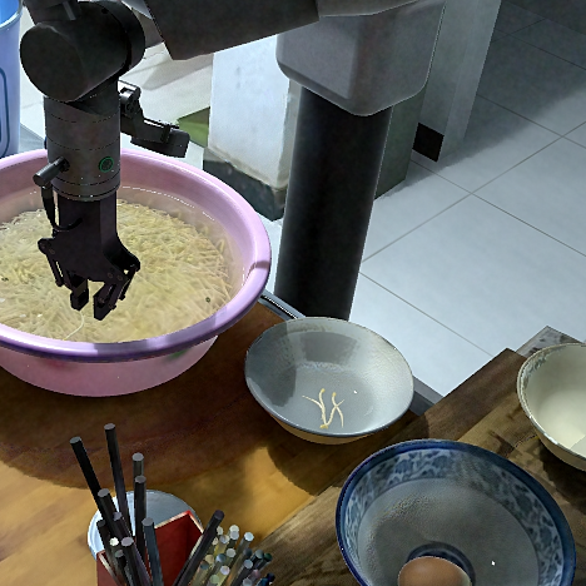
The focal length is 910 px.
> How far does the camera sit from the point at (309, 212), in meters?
1.311 m
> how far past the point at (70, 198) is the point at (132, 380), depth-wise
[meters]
0.144 m
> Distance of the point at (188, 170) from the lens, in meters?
1.050 m
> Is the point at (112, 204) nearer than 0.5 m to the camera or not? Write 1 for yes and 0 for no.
0
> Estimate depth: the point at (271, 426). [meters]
0.918 m
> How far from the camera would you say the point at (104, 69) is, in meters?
0.677 m
